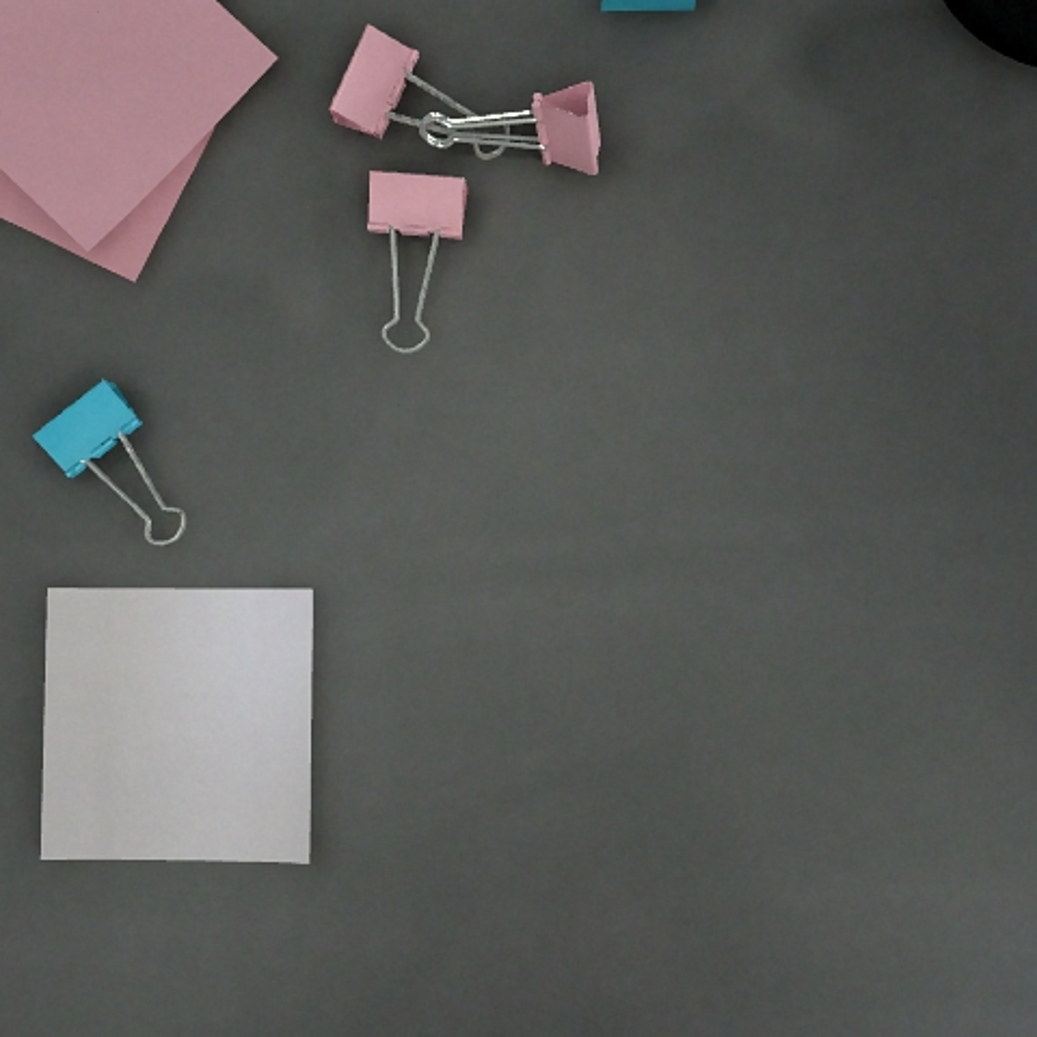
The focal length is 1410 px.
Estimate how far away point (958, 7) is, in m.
0.373
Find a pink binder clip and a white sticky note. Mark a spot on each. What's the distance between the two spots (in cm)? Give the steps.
Pink binder clip: pixel (357, 93), depth ≈ 37.7 cm
White sticky note: pixel (230, 768), depth ≈ 37.5 cm
Difference in the image plane ≈ 18.3 cm
Depth difference = 37.7 - 37.5 = 0.2 cm
Straight-line distance = sqrt(difference in the image plane^2 + depth difference^2) = sqrt(18.3^2 + 0.2^2) = 18.3 cm
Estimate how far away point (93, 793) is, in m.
0.377
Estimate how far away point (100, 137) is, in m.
0.386
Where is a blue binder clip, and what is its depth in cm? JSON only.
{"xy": [78, 422], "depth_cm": 37.6}
